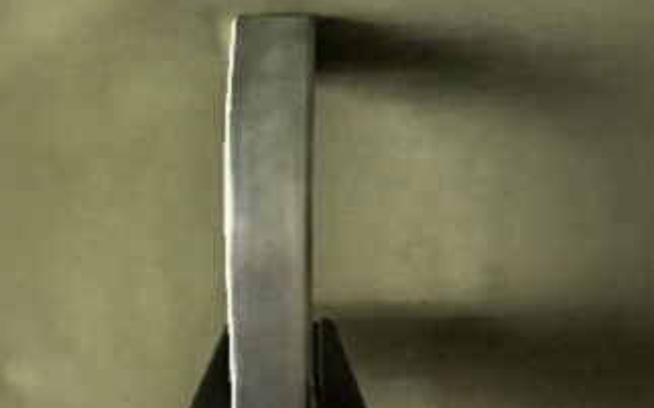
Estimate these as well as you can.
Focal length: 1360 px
In this picture, how far from the camera is the surface at (583,348)? In inches, please.
About 7.6 inches.

Let me know the depth of the surface at (401,350). In inches, please.
About 7.6 inches from the camera.

Report the depth value at the surface at (212,386). In inches, please.
It's roughly 6.5 inches from the lens.

Who is nearer to the camera, the surface at (145,394) or the surface at (486,76)?
I'd say the surface at (486,76).

Estimate how far from the lens the surface at (496,141) is. In inches, please.
6.8 inches, roughly.

From this vantage point, how far off is the surface at (305,7)? In inches, please.
It's 6.3 inches away.

